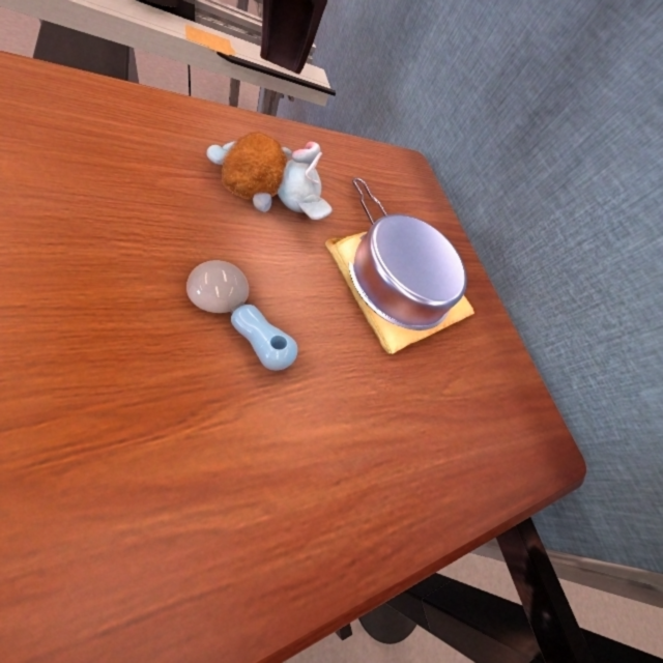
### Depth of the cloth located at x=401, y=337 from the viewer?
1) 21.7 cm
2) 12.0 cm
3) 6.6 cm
1

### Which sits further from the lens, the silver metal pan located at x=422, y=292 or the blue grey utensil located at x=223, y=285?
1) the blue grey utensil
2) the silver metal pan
2

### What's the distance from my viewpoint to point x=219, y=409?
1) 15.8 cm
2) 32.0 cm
1

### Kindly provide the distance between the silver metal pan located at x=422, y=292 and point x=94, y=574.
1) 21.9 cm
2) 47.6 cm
1

